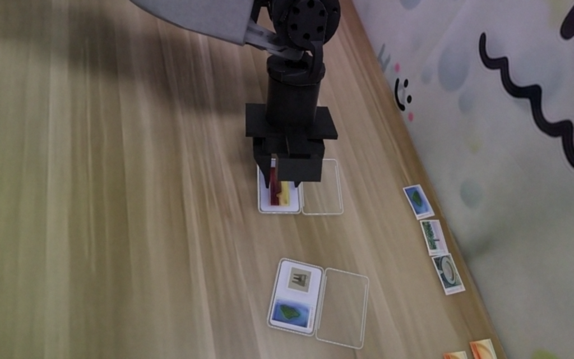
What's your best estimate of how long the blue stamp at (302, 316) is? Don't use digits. fifty-one millimetres
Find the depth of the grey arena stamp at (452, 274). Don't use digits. four hundred eighty-six millimetres
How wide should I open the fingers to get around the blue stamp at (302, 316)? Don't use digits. thirty-one millimetres
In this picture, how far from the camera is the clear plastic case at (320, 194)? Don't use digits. five hundred two millimetres
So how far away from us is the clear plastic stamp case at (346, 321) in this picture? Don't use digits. four hundred thirty-three millimetres
